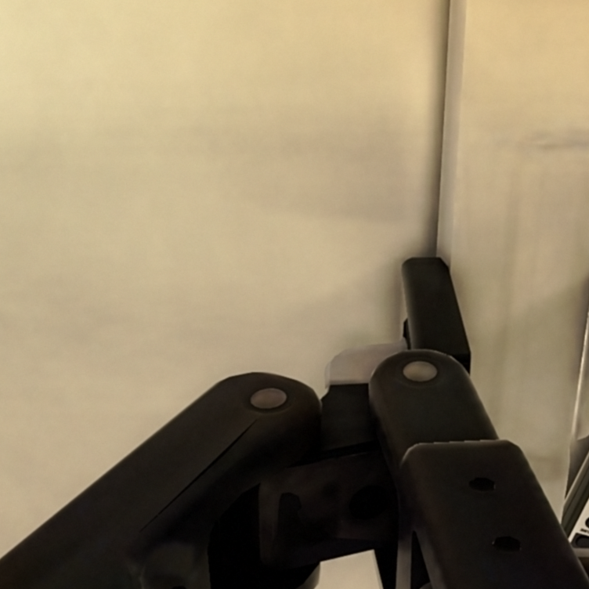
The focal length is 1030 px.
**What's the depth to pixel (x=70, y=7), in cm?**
approx. 15.1 cm

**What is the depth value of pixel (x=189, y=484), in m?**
approx. 0.104 m

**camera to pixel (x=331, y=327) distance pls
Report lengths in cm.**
approx. 17.2 cm

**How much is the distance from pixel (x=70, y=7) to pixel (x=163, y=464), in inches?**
approx. 3.0 in

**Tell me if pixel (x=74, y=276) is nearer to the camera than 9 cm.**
no

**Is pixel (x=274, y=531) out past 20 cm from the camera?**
no

